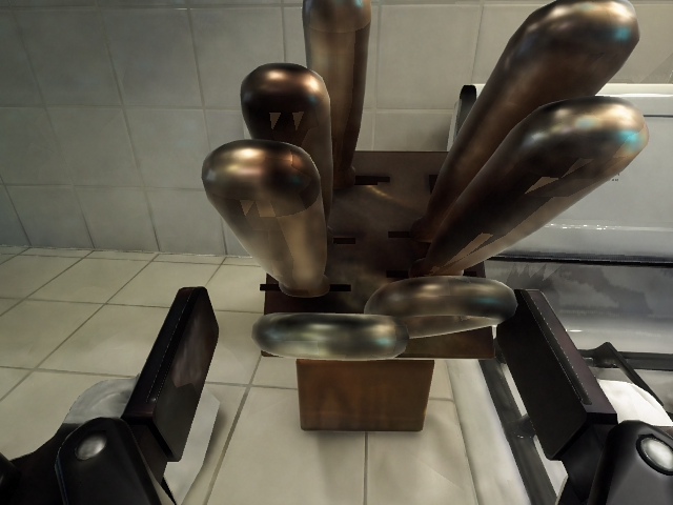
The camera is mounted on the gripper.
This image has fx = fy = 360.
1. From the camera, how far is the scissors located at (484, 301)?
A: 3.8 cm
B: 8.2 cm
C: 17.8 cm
B: 8.2 cm
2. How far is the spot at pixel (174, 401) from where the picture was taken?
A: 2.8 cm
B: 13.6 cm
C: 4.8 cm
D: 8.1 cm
D: 8.1 cm
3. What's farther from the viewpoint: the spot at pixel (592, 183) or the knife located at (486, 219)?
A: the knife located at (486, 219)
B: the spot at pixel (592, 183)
A: the knife located at (486, 219)
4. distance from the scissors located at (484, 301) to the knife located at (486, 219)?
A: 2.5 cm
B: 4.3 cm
A: 2.5 cm
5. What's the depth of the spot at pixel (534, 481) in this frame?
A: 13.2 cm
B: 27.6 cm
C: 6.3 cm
B: 27.6 cm
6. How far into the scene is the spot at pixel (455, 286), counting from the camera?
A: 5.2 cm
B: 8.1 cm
B: 8.1 cm
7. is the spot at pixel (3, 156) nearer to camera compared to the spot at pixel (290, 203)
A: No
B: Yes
A: No
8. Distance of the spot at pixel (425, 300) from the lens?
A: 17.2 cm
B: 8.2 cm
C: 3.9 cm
B: 8.2 cm
